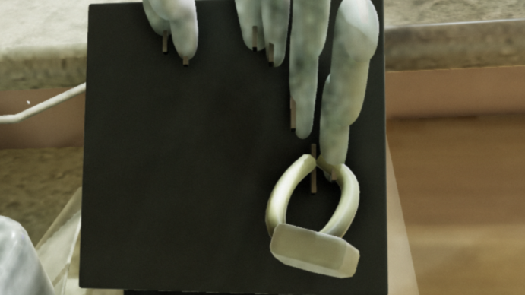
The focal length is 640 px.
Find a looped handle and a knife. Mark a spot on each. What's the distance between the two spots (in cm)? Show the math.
Looped handle: at (295, 240), depth ≈ 17.6 cm
Knife: at (352, 42), depth ≈ 17.3 cm
Difference across the image ≈ 5.5 cm
Depth difference = 17.6 - 17.3 = 0.3 cm
Straight-line distance = √(difference across the image² + depth difference²) = √(5.5² + 0.3²) = 5.5 cm
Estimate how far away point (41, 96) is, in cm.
52.7
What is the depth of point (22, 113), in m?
0.392
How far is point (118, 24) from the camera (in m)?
0.286
